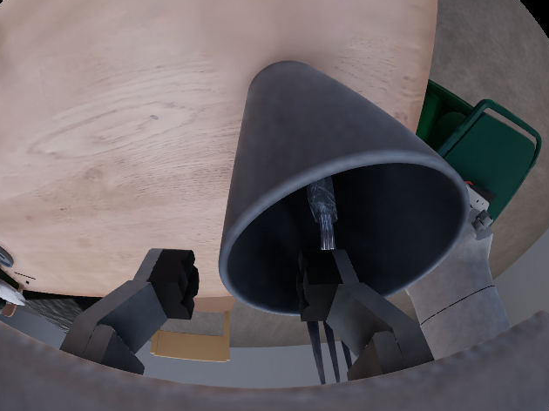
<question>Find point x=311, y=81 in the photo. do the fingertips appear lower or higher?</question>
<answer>Lower</answer>
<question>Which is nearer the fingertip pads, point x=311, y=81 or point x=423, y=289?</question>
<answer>Point x=311, y=81</answer>
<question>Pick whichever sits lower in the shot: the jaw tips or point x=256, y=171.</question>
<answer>The jaw tips</answer>
